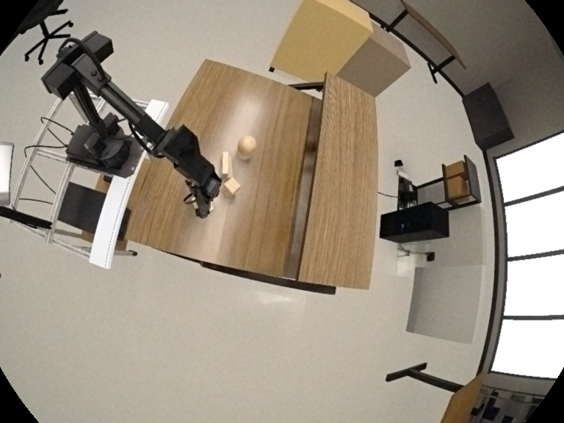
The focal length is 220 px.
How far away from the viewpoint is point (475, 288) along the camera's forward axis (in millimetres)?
1123

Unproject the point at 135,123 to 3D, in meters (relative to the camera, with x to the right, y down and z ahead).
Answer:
(-0.201, -0.120, 0.242)

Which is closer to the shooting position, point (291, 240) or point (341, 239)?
point (341, 239)

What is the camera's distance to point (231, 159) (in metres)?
0.58

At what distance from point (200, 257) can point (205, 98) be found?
0.47 metres

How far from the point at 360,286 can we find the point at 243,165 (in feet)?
1.43

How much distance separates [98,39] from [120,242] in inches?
38.13

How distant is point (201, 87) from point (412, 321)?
218.8 cm

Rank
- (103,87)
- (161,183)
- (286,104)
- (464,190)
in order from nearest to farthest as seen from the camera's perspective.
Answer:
(103,87)
(161,183)
(286,104)
(464,190)

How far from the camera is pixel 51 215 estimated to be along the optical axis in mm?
377

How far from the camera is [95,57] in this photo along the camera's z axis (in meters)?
0.15

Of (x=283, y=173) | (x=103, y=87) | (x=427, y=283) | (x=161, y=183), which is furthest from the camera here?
(x=427, y=283)

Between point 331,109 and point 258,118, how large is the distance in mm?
220

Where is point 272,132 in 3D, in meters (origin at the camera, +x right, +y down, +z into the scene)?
(-0.028, -0.239, 0.644)

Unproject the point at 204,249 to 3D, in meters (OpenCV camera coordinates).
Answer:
(-0.189, 0.092, 0.513)

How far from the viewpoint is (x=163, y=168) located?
0.51m

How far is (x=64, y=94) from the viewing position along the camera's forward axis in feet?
0.51

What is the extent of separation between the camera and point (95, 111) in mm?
293

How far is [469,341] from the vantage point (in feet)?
3.27

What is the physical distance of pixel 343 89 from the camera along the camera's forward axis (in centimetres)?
61.4

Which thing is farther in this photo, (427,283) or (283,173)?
(427,283)

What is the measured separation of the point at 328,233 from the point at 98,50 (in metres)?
0.54

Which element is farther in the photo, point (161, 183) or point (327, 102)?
point (327, 102)
